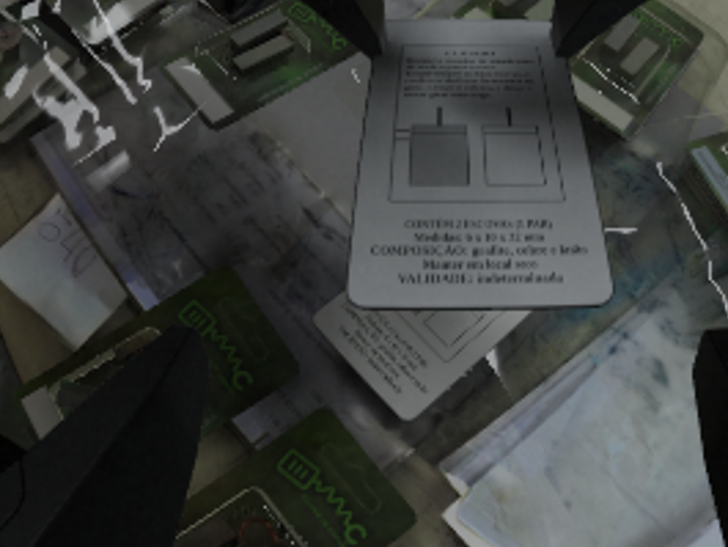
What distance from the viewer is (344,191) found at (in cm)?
30.4

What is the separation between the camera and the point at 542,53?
0.18 m

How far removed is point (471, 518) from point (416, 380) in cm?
5.5

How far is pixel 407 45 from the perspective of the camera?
191 millimetres

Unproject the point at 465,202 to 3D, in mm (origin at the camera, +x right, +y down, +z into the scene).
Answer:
(22, -16, 152)

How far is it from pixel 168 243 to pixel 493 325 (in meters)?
0.14

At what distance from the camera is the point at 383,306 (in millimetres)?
139

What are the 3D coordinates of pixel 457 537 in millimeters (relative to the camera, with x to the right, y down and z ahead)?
(31, 98, 244)

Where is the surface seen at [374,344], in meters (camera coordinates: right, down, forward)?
(0.004, 0.027, 0.260)

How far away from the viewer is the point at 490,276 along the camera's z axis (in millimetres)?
141

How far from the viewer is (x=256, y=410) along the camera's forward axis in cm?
25.7

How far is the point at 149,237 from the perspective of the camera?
0.28 m

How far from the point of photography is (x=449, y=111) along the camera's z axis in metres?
0.17

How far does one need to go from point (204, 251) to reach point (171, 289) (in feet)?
0.07

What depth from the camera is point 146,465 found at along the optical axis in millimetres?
90
